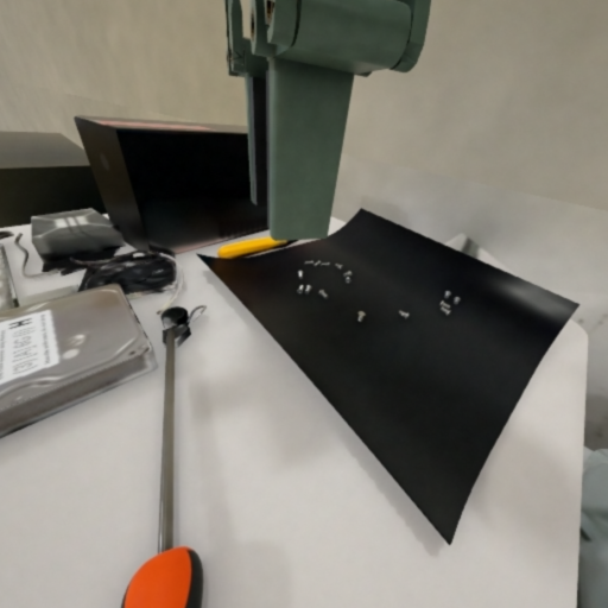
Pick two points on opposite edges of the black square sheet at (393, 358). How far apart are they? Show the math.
Real size ≈ 32.3 cm
Edge pixels: (199, 254), (508, 420)
Apparent size = √((508 − 199)² + (420 − 254)²) = 351 px
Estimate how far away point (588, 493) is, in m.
0.325
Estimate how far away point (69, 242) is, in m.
0.289
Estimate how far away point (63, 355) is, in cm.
17.1
